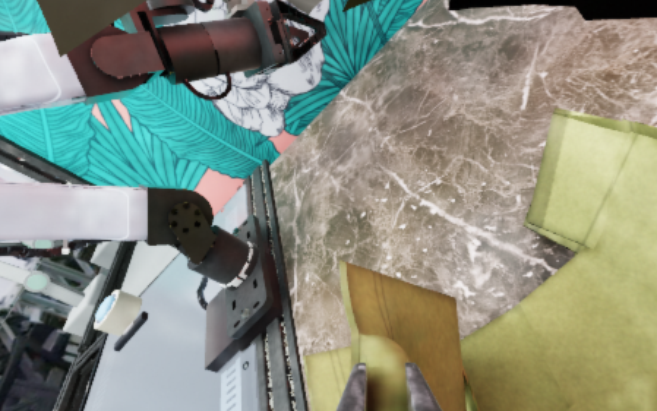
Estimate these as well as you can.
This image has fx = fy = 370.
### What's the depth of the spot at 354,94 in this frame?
24.9 inches

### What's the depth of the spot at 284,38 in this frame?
18.3 inches

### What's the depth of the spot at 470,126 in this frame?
14.8 inches

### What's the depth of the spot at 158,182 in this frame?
29.9 inches

